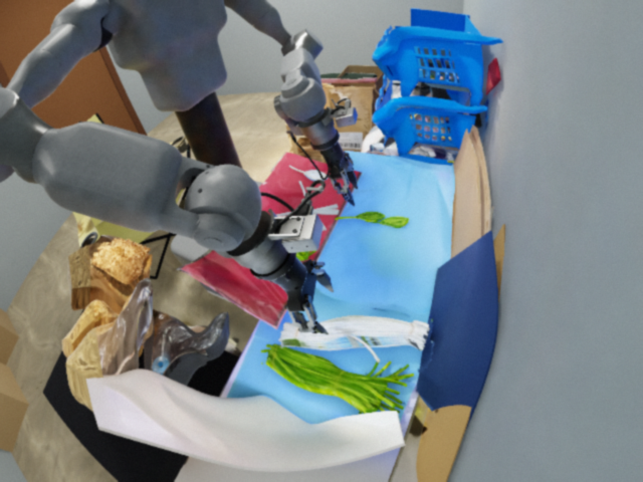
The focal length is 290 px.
distance camera the navy blue board at <459, 378>
(in cm) Return JSON.
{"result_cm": 44.3}

which is deeper the brown cardboard sheets at <467, 224> or the blue plastic rack at <443, 105>
Return JSON.
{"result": "blue plastic rack"}

the depth at the spot at <154, 414> in cm? Return JSON.
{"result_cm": 33.4}

what is distance of the large white sheet at <211, 438> to the camera
(in cm) Return JSON.
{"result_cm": 35.1}

